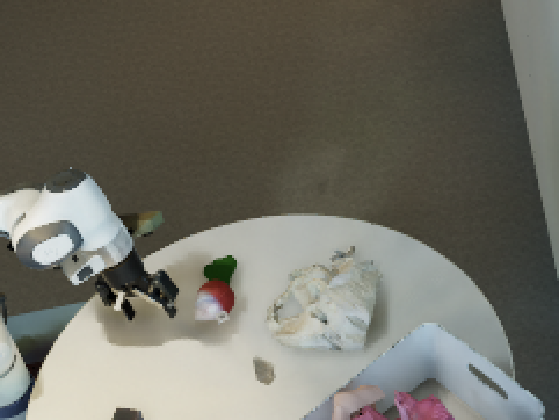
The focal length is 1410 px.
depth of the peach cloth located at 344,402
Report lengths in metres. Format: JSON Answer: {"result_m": 2.34}
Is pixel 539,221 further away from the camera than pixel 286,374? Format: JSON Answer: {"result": true}
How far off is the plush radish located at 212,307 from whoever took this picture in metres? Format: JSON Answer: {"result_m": 2.70}
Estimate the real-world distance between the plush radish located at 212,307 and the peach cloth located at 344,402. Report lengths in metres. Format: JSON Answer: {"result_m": 0.45}
